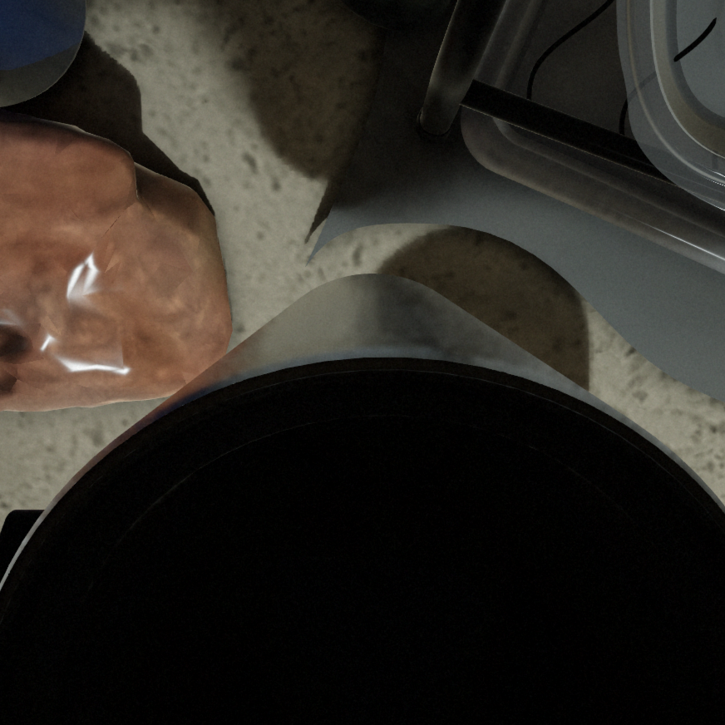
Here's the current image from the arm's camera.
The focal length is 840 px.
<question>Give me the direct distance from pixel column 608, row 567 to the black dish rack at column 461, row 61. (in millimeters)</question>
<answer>Roughly 187 millimeters.</answer>
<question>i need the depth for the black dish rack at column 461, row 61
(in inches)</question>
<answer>Roughly 10.1 inches.</answer>
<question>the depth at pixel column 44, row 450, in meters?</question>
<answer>Roughly 0.405 meters.</answer>
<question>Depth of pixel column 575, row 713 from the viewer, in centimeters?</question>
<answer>Roughly 11.6 centimeters.</answer>
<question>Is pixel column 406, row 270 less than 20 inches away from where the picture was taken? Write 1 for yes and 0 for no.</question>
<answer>1</answer>
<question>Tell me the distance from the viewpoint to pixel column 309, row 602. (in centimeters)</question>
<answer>Roughly 17.8 centimeters.</answer>
